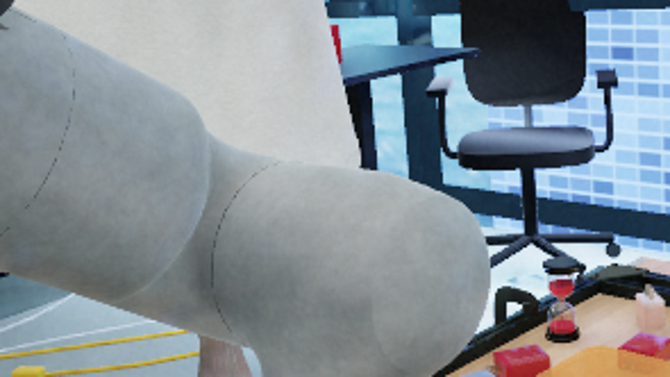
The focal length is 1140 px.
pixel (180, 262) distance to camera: 24.2 inches
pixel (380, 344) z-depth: 21.9 inches
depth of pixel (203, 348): 37.5 inches
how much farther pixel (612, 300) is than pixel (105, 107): 41.7 inches
